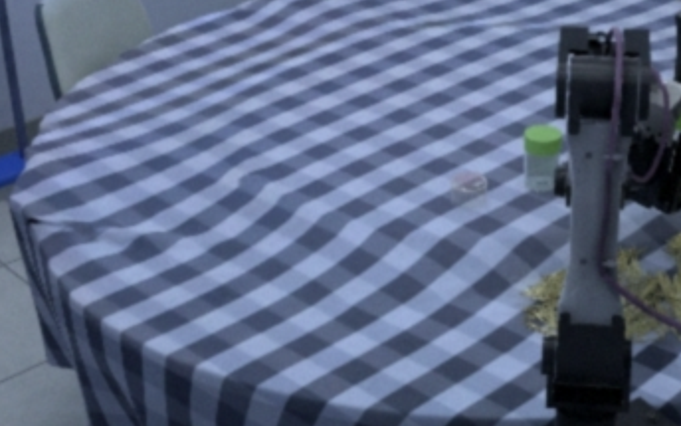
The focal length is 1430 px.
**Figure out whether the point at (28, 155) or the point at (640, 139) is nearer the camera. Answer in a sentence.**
In this photo, of the point at (640, 139) and the point at (28, 155), the one closer to the camera is the point at (640, 139).

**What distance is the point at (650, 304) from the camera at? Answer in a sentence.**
Seen from the camera, the point at (650, 304) lies at a depth of 171 centimetres.

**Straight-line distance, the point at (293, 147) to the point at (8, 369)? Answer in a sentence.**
The point at (293, 147) and the point at (8, 369) are 116 centimetres apart.

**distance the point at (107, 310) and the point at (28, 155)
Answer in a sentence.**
In the real scene, the point at (107, 310) and the point at (28, 155) are separated by 41 centimetres, point to point.

